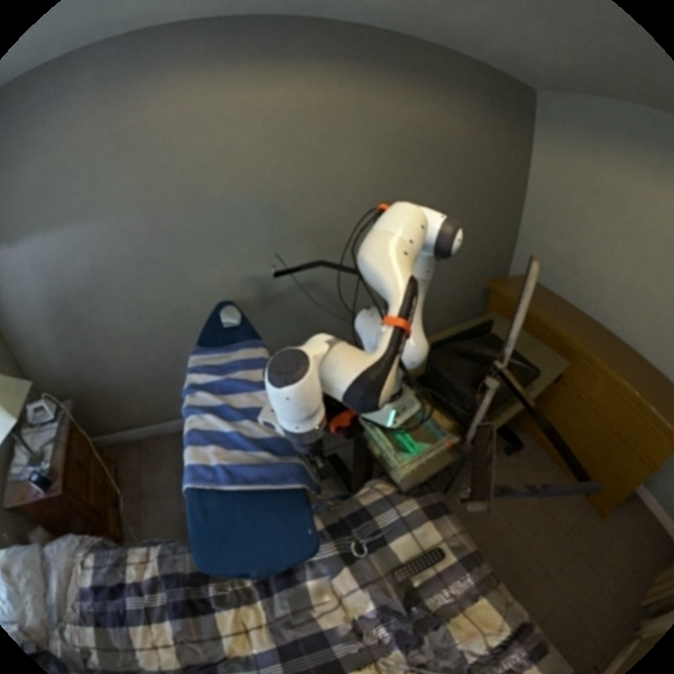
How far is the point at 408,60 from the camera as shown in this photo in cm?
113.9

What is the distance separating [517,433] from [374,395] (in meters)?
2.04

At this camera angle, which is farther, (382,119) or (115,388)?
(115,388)

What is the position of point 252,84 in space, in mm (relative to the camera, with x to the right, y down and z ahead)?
(-385, -1158, 1013)

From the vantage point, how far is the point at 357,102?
122.5 centimetres

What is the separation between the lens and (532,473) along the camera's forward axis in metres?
1.61

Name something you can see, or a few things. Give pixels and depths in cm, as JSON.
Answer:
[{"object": "table lamp", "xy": [0, 395], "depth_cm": 62.9}, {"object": "brown wooden furniture", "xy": [77, 473], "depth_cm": 106.0}, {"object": "black remote", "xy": [409, 569], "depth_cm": 66.2}]

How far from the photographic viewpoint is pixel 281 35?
0.90 meters

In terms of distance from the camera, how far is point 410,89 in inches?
49.31

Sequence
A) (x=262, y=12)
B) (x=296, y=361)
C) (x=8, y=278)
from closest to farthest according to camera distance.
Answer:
(x=296, y=361), (x=262, y=12), (x=8, y=278)

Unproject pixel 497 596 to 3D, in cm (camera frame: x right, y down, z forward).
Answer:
(47.0, 75.1, 56.1)

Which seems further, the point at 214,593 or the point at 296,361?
the point at 214,593

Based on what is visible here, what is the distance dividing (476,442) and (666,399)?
5.649ft

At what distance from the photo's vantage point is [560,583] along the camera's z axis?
96.0 centimetres

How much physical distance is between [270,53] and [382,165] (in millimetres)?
853

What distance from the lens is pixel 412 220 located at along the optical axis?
0.54 metres

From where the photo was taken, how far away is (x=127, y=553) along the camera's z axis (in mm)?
661

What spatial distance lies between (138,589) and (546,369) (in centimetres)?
193.0
